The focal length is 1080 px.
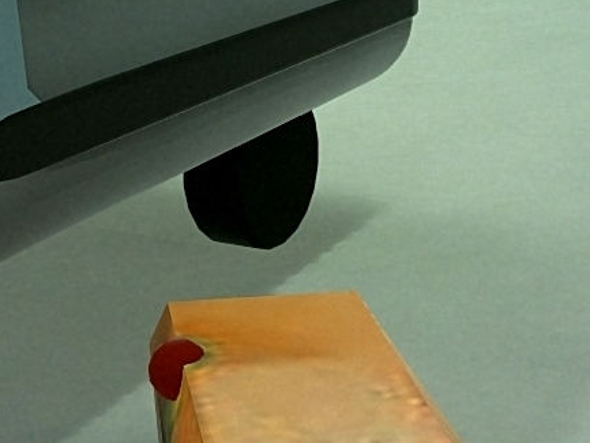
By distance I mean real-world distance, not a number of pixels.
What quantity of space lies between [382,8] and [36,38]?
0.33 metres

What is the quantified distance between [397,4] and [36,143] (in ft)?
1.18

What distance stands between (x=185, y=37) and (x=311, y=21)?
0.12m

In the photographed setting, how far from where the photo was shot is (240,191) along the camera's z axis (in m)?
0.71

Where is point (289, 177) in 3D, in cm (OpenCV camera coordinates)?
(-0.4, -3.1, 76.8)

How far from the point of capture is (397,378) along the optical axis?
349 millimetres

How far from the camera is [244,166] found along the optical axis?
71.2cm

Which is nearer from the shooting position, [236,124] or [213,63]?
[213,63]

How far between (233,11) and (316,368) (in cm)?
25.7

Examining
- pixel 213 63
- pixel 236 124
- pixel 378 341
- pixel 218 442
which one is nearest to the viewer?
pixel 218 442

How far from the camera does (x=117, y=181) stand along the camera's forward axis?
0.50 m

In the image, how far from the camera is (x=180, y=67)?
0.52m

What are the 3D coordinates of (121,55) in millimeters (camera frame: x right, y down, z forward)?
(-77, -75, 481)

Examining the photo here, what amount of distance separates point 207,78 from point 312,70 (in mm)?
116

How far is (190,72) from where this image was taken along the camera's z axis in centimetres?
52.6

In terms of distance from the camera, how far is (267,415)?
12.99 inches

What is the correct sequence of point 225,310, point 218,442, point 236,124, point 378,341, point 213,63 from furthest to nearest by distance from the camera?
point 236,124, point 213,63, point 225,310, point 378,341, point 218,442

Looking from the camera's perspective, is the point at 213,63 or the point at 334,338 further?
the point at 213,63

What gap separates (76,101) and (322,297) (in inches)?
5.39

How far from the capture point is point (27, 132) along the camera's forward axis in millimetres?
431

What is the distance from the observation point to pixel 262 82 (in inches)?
23.31

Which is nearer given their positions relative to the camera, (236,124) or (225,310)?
(225,310)

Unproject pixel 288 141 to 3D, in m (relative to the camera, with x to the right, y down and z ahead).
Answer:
(-0.005, -0.056, 0.760)
